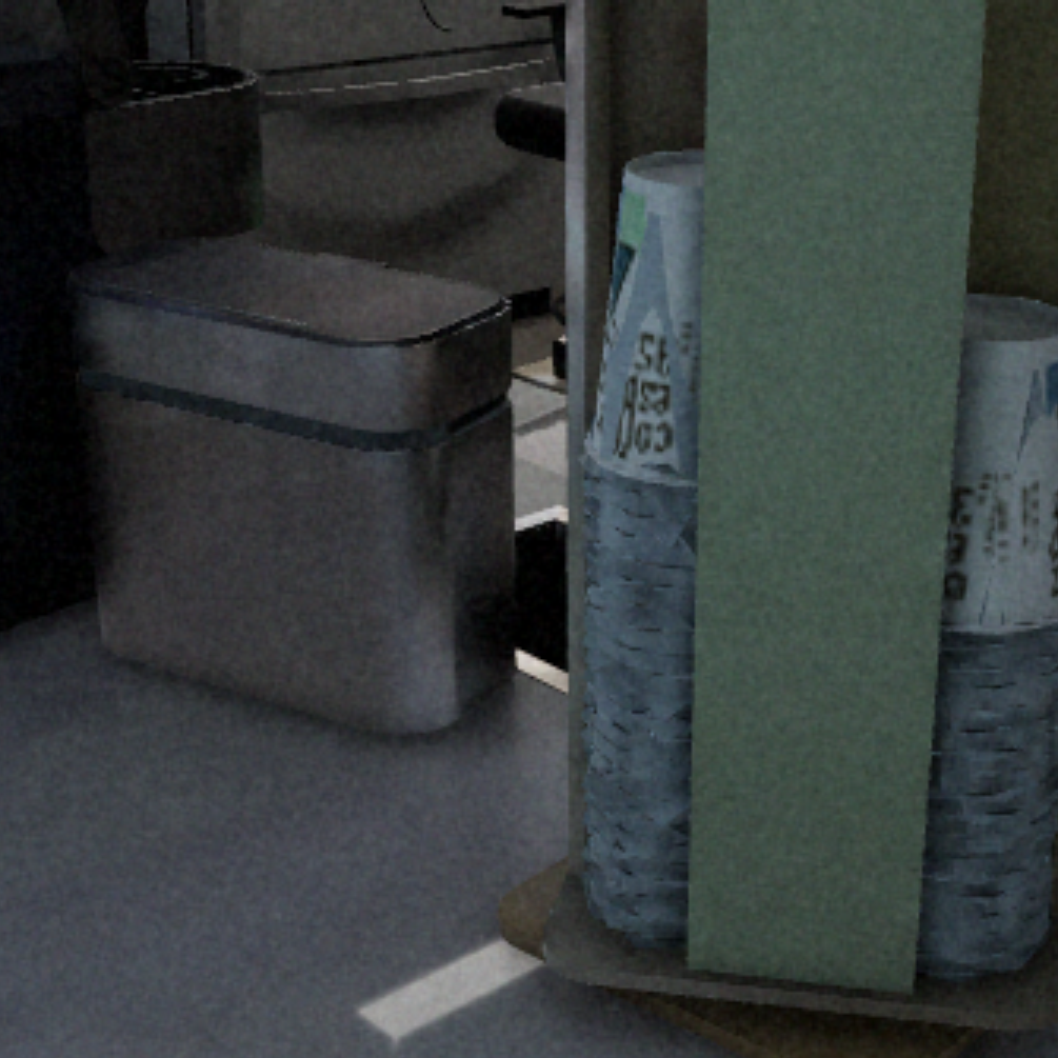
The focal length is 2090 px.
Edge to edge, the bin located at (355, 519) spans 0.243 m.
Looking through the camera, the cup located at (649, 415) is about 0.791 m away.
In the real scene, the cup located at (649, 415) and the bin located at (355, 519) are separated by 0.325 m, point to point.
